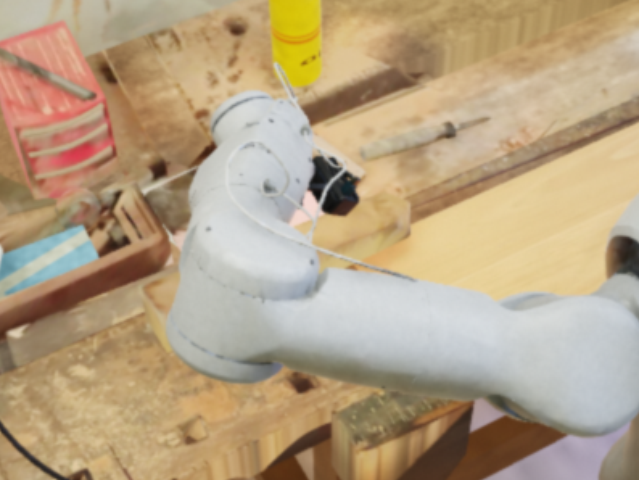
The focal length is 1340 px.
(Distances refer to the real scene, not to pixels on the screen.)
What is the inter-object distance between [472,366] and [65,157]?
0.792m

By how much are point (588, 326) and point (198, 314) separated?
314 millimetres

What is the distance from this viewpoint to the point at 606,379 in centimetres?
108.2

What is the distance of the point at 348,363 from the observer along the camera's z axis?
3.405ft

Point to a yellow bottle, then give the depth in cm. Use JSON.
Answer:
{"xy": [288, 36], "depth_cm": 177.1}

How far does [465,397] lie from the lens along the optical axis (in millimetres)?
1087

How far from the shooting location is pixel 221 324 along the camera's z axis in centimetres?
101.6

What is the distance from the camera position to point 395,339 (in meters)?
1.039

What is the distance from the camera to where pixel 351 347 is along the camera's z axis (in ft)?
3.382

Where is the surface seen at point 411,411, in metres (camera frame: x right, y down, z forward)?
(0.107, 0.199, 1.564)

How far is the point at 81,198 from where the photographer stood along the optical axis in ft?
5.620

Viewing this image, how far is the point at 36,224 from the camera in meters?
1.711

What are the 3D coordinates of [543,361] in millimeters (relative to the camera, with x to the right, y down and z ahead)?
(179, 97, 1071)

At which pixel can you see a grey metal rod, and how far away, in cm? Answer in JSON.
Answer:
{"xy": [74, 87], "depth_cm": 165.5}

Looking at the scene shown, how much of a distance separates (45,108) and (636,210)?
30.80 inches

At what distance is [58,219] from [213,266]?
756mm

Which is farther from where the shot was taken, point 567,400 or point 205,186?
point 205,186

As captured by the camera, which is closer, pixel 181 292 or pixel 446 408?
pixel 181 292

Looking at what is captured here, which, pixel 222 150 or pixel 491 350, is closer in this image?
pixel 491 350
